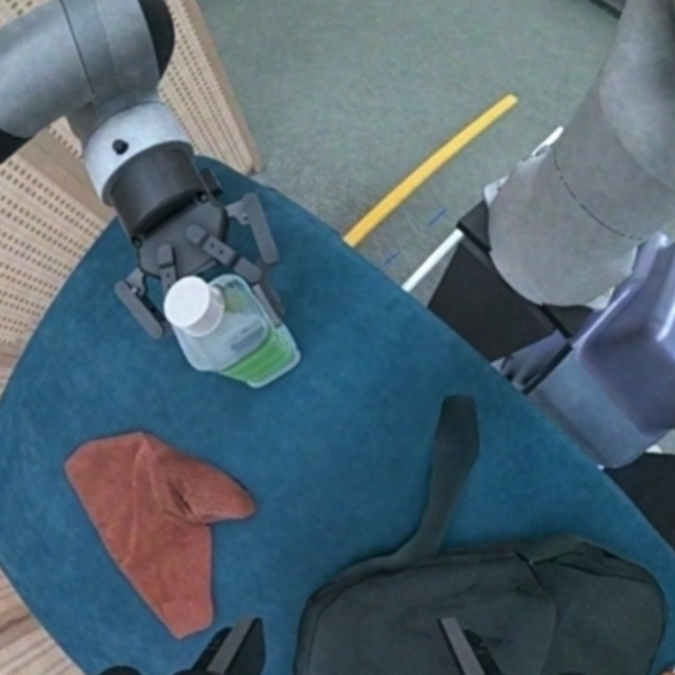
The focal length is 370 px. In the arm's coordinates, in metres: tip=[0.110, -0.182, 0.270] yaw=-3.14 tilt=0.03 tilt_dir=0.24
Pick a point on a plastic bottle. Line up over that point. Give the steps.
Plastic bottle: pixel (226, 349)
Where the gripper would land: (361, 501)
Offset right in the image ≈ -0.084 m
Offset up in the image ≈ 0.122 m
Image right, in the arm's axes = (cos(yaw), sin(yaw)) = (cos(-3.14), sin(-3.14)) = (-1.000, -0.002)
Image up, in the arm's axes = (-sin(yaw), cos(yaw)) = (0.002, -1.000)
Move = offset right × image right + offset up × image up = -0.084 × (-1.000, -0.002) + 0.122 × (0.002, -1.000) = (0.084, -0.122) m
New position = tip + move = (0.110, -0.182) + (0.084, -0.122) = (0.194, -0.304) m
Distance to move = √(0.084² + (-0.122)²) = 0.148 m
Lined up already (within 0.02 m)? 0.148 ≥ 0.02, so no
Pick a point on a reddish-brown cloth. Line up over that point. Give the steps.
Reddish-brown cloth: pixel (110, 478)
Where the gripper would land: (361, 501)
Offset right in the image ≈ -0.284 m
Offset up in the image ≈ 0.004 m
Image right, in the arm's axes = (cos(yaw), sin(yaw)) = (cos(-3.14), sin(-3.14)) = (-1.000, -0.002)
Image up, in the arm's axes = (-sin(yaw), cos(yaw)) = (0.002, -1.000)
Move = offset right × image right + offset up × image up = -0.284 × (-1.000, -0.002) + 0.004 × (0.002, -1.000) = (0.284, -0.003) m
New position = tip + move = (0.110, -0.182) + (0.284, -0.003) = (0.394, -0.185) m
Distance to move = √(0.284² + (-0.003)²) = 0.284 m
Lined up already (within 0.02 m)? 0.284 ≥ 0.02, so no
